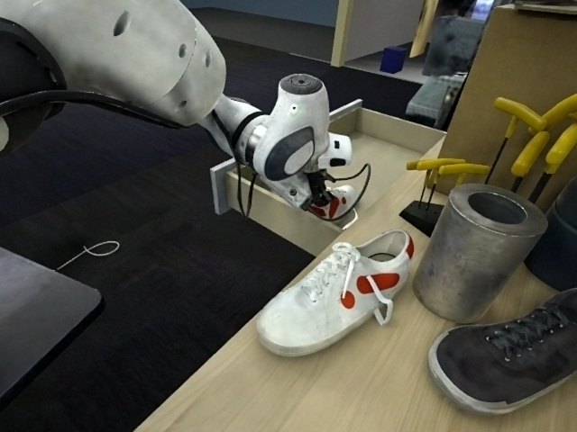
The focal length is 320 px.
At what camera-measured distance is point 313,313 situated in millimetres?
370

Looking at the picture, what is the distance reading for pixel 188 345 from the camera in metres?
1.296

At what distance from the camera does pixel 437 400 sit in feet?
1.115

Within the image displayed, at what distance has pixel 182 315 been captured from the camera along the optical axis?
1.402 metres

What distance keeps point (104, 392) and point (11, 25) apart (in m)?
1.312

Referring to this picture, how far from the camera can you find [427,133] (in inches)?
43.97

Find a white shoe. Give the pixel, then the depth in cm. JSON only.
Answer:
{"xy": [329, 292], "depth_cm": 38.3}

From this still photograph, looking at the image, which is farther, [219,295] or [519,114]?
[219,295]

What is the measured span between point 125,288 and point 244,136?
4.274 feet

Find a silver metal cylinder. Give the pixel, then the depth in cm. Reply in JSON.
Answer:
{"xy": [453, 275], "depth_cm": 37.9}

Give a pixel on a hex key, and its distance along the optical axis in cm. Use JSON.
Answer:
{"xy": [464, 170], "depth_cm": 49.8}

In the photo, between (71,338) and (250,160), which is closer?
(71,338)

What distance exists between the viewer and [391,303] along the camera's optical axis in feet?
1.292

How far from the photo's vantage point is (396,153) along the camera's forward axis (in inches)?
45.49

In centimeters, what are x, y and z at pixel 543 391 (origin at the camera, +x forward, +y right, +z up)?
(33.0, 26.5, -18.4)

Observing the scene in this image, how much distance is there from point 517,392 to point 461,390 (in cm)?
5.8

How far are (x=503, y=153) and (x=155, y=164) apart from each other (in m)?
2.339

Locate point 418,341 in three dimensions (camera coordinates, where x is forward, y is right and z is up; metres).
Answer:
(0.393, 0.161, -0.156)

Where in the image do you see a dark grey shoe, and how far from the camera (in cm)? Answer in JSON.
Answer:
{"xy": [474, 372], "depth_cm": 32.6}

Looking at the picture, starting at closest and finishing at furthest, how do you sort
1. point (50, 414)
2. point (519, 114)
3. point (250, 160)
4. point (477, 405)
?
1. point (477, 405)
2. point (519, 114)
3. point (250, 160)
4. point (50, 414)

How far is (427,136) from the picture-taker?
1121mm
